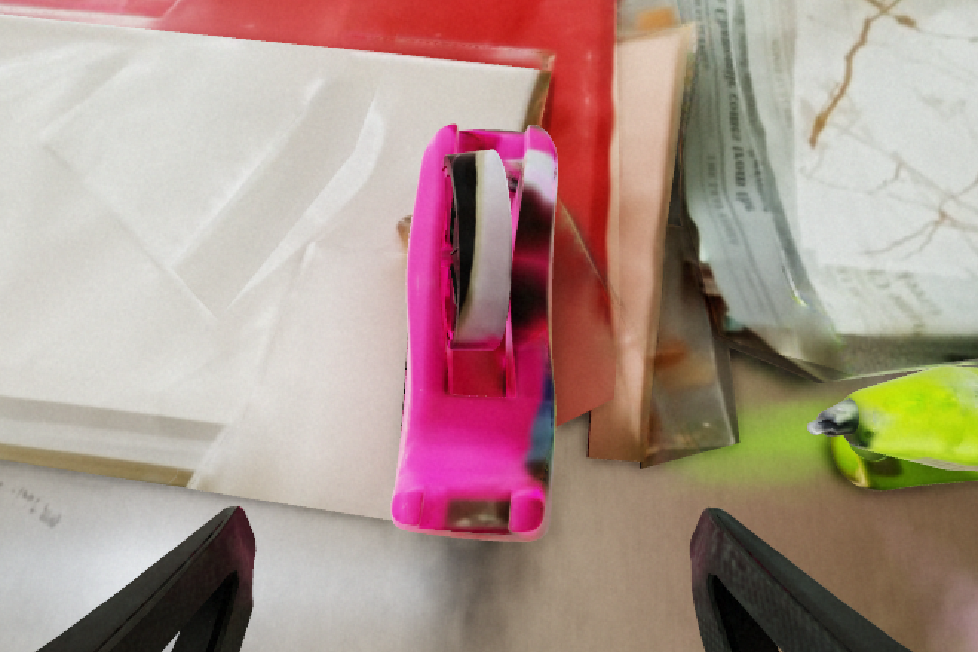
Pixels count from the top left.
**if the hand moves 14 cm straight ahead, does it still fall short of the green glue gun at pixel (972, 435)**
no

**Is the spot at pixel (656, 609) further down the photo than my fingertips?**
yes

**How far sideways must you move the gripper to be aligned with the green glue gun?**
right 18.1 cm

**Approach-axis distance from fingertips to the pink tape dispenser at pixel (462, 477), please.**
6.8 cm

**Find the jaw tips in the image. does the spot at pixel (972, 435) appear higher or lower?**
higher

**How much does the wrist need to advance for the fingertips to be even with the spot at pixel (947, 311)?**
17.7 cm

